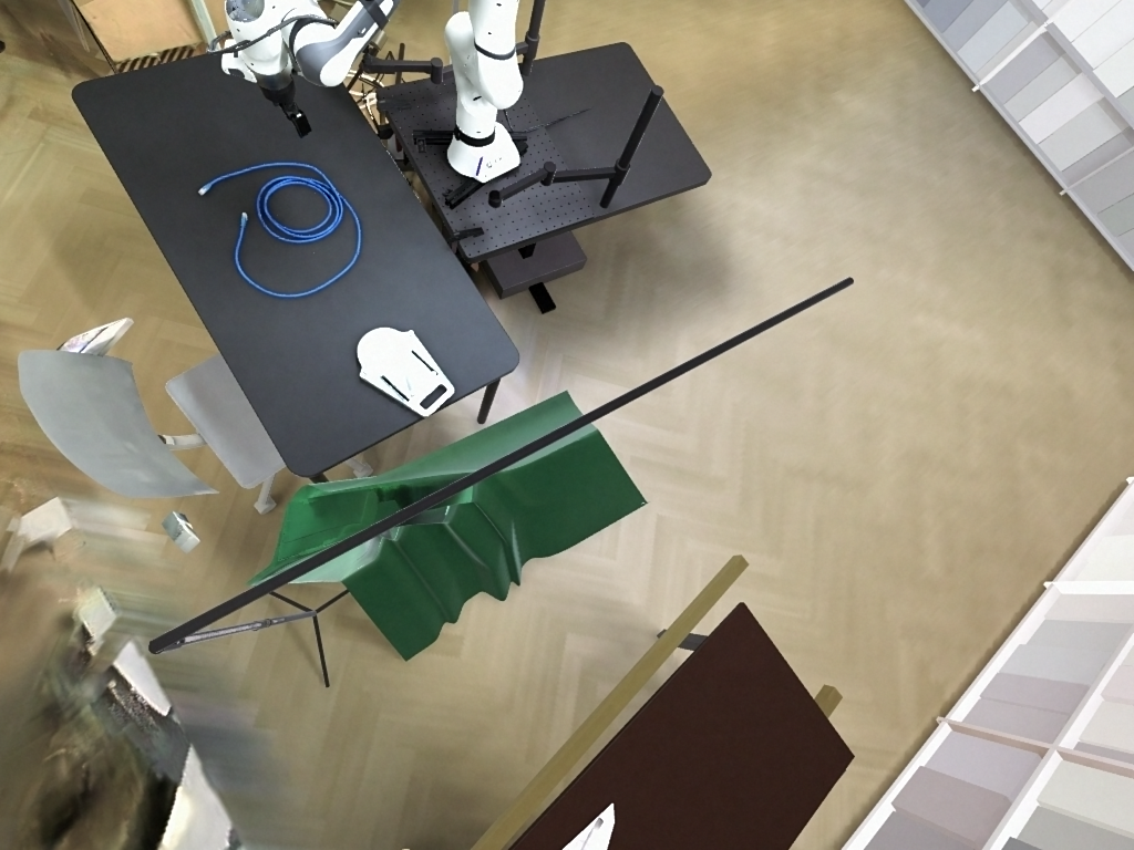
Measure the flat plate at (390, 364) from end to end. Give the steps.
True size ~ 28.2 cm
Edge pixels: (366, 334), (438, 407)
Size in pixels = sqrt((438 - 366)**2 + (407 - 334)**2) = 103 px
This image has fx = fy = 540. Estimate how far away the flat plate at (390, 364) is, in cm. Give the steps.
Depth = focal length * true size / size in pixels = 540 * 28.2 / 103 = 147.8 cm
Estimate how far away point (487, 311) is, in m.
1.621
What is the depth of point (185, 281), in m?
1.431
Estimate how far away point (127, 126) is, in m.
1.511
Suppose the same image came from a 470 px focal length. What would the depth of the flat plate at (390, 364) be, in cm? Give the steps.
Depth = focal length * true size / size in pixels = 470 * 28.2 / 103 = 128.7 cm
